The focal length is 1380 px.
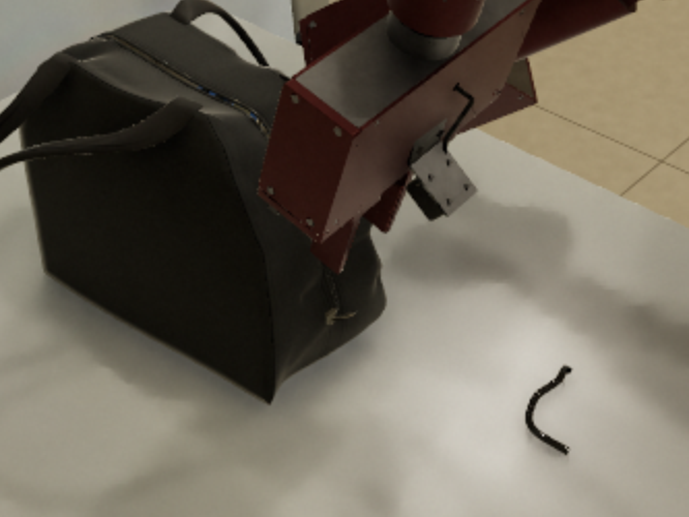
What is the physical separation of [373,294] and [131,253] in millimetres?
159

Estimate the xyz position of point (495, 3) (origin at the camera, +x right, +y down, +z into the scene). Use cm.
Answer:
(7.8, -13.2, 70.5)

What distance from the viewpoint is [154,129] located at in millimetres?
806

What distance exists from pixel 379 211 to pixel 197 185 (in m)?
0.11

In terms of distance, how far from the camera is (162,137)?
806 mm

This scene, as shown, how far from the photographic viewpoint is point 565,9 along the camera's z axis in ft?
2.76

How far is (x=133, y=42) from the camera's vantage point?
89.6 cm

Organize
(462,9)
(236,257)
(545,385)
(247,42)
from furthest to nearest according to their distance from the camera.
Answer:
(247,42) → (545,385) → (236,257) → (462,9)

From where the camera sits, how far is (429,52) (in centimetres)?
66.5

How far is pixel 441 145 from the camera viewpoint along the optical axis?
2.408 feet

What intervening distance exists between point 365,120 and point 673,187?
191.8 cm

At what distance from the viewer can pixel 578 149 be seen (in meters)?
2.56

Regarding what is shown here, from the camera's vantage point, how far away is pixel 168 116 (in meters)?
0.81

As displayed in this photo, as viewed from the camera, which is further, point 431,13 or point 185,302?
point 185,302

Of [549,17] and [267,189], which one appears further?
[549,17]

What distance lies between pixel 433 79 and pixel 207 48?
0.26 m

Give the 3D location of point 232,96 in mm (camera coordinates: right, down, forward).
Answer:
(-69, -100, 844)
